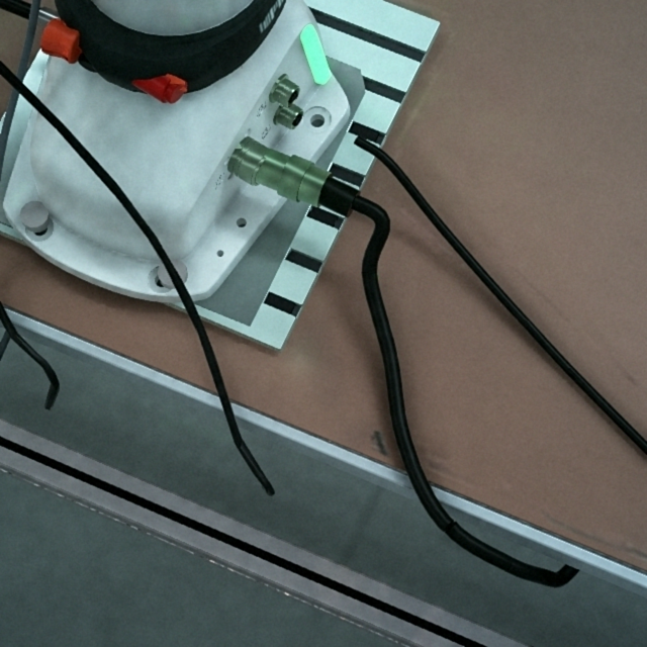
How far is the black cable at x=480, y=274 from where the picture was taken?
107.8 cm
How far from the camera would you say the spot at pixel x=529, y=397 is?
106.7 cm
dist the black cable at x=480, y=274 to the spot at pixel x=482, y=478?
11.7 cm
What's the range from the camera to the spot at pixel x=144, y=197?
104.1 cm
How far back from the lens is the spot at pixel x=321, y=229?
110.0 cm
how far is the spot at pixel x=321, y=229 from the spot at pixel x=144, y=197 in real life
11.6 cm
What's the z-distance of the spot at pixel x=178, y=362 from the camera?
108.7 cm
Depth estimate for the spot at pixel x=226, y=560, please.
163.8 cm
